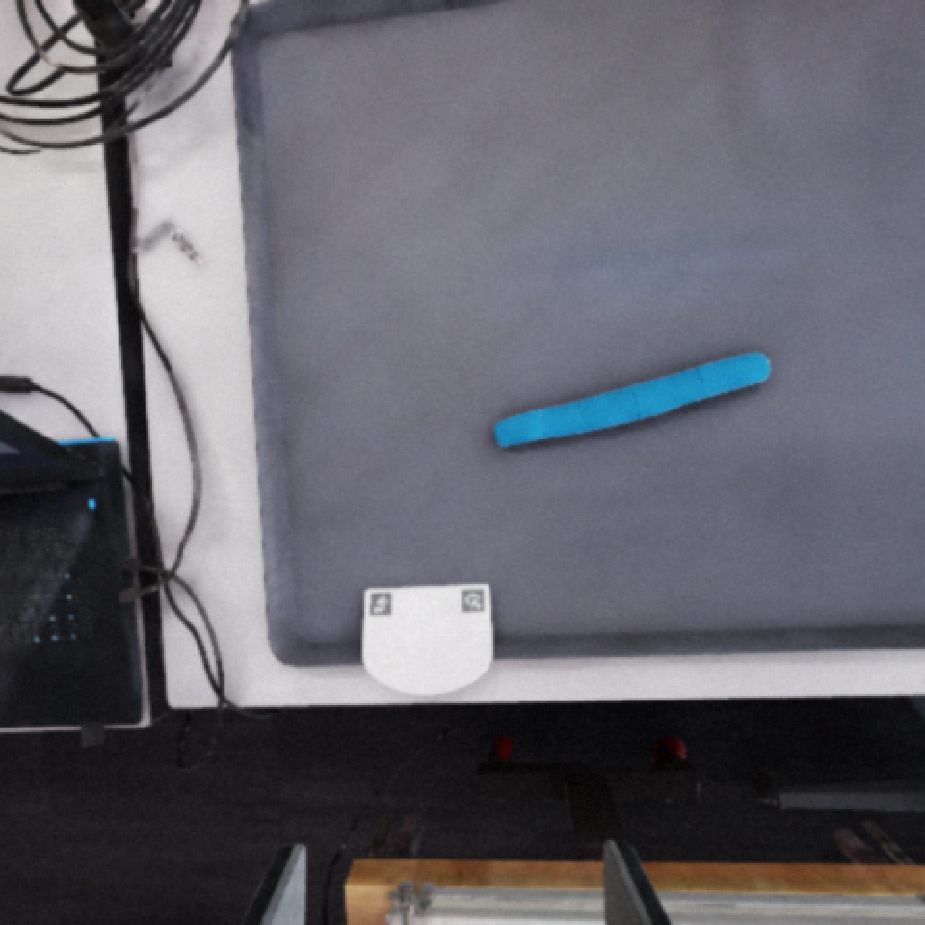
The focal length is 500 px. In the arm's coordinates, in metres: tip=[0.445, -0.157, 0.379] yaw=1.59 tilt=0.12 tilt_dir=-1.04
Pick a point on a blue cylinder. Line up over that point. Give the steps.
Blue cylinder: at (717, 380)
Spot straight below the gripper: (490, 568)
Offset right in the picture ≈ 0.194 m
Offset up in the picture ≈ 0.168 m
Picture right, in the arm's axes = (cos(yaw), sin(yaw)) = (cos(1.59), sin(1.59)) = (-0.019, 1.000)
Picture up, in the arm's axes = (-sin(yaw), cos(yaw)) = (-1.000, -0.019)
Move = offset right × picture right + offset up × picture up = 0.194 × (-0.019, 1.000) + 0.168 × (-1.000, -0.019) = (-0.172, 0.191) m
New position = tip + move = (0.445, -0.157) + (-0.172, 0.191) = (0.273, 0.034) m
Length of the move = √((-0.172)² + 0.191²) = 0.257 m
Lined up already (within 0.02 m)? 0.257 ≥ 0.02, so no
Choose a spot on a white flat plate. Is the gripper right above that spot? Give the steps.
White flat plate: at (417, 658)
Spot straight below the gripper: (490, 568)
Offset right in the picture ≈ -0.066 m
Offset up in the picture ≈ -0.077 m
Picture right, in the arm's axes = (cos(yaw), sin(yaw)) = (cos(1.59), sin(1.59)) = (-0.019, 1.000)
Picture up, in the arm's axes = (-sin(yaw), cos(yaw)) = (-1.000, -0.019)
Move = offset right × picture right + offset up × picture up = -0.066 × (-0.019, 1.000) + (-0.077) × (-1.000, -0.019) = (0.078, -0.065) m
New position = tip + move = (0.445, -0.157) + (0.078, -0.065) = (0.523, -0.222) m
Length of the move = √(0.078² + (-0.065)²) = 0.102 m
Lined up (within 0.02 m)? 0.102 ≥ 0.02, so no
